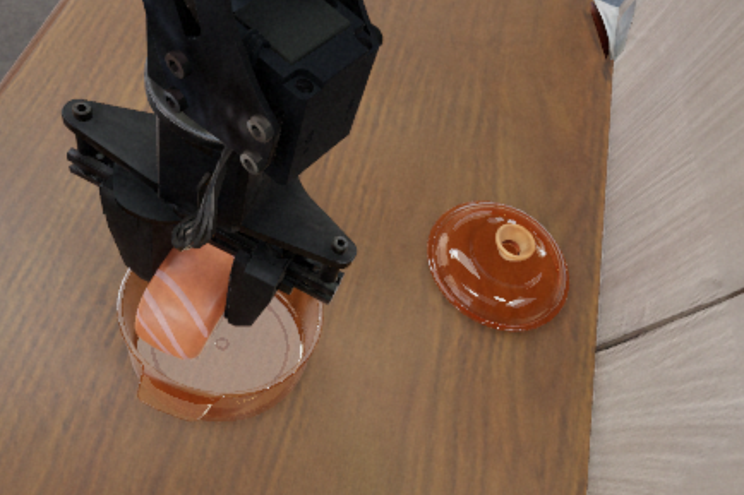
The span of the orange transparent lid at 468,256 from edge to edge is 9 cm.
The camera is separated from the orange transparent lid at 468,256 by 37 cm.
